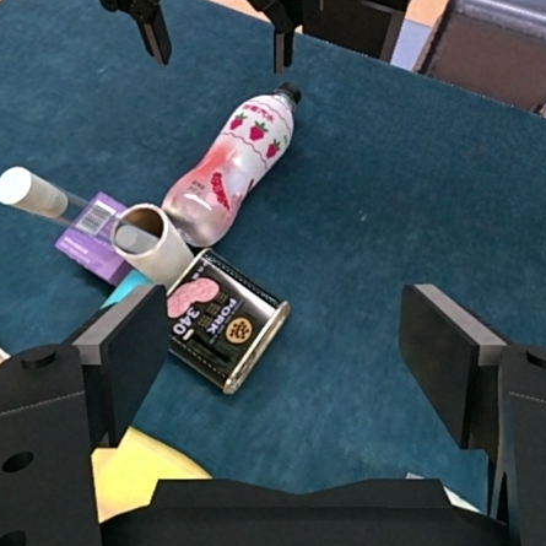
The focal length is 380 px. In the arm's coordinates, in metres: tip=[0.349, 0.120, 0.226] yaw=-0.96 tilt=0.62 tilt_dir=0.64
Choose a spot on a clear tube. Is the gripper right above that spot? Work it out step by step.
Clear tube: at (57, 212)
Where the gripper would land: (282, 376)
Gap right in the image ≈ -0.128 m
Gap up in the image ≈ 0.076 m
Image right, in the arm's axes = (cos(yaw), sin(yaw)) = (cos(-0.96), sin(-0.96)) = (0.574, -0.819)
Image up, in the arm's axes = (-sin(yaw), cos(yaw)) = (0.819, 0.574)
Move = gap right × image right + gap up × image up = -0.128 × (0.574, -0.819) + 0.076 × (0.819, 0.574) = (-0.011, 0.148) m
Target = tip + move = (0.349, 0.120) + (-0.011, 0.148) = (0.338, 0.268) m
Distance to move = √((-0.011)² + 0.148²) = 0.148 m
Lined up (within 0.02 m)? 0.148 ≥ 0.02, so no
